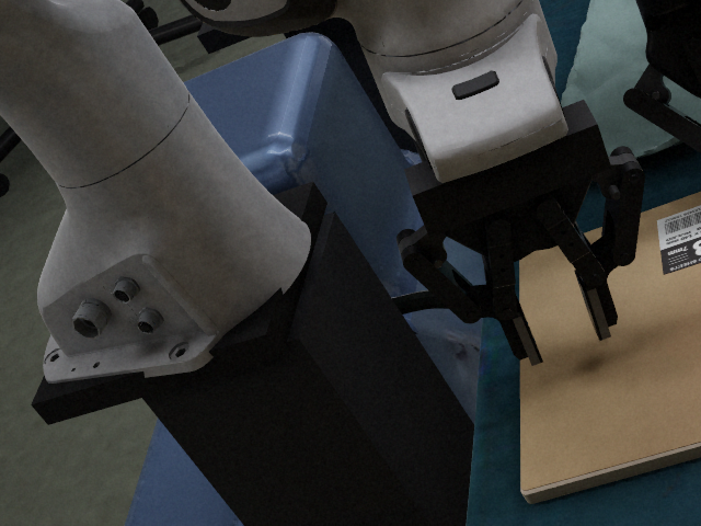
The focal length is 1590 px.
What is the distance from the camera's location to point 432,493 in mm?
1198

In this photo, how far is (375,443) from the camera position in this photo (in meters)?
1.137

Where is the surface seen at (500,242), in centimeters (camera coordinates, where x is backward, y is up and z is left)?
(-82.0, 1.0, -7.7)

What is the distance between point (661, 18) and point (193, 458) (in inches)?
19.42

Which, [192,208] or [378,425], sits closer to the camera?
[192,208]

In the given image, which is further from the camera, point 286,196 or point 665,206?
point 286,196

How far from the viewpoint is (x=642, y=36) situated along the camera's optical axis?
1.138m

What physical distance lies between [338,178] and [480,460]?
17.67 inches

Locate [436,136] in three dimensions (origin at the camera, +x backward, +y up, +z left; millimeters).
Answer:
(-715, 57, -39)

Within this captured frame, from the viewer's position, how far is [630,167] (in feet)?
2.678

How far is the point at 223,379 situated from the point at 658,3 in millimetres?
418

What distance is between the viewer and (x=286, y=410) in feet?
3.700

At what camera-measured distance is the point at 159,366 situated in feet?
3.591

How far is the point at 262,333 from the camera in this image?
106.5 cm

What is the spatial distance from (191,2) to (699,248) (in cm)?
33.7

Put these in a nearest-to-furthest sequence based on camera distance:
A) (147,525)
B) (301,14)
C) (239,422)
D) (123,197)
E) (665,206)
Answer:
(301,14)
(665,206)
(123,197)
(239,422)
(147,525)

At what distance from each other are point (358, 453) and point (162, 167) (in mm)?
258

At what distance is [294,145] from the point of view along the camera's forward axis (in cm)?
125.3

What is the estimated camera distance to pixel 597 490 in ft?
2.717

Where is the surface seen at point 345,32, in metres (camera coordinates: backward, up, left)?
(-1.509, 0.219, 0.005)

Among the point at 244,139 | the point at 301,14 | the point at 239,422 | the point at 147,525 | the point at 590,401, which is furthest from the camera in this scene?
the point at 147,525

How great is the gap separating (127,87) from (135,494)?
76.8 cm

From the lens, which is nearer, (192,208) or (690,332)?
(690,332)
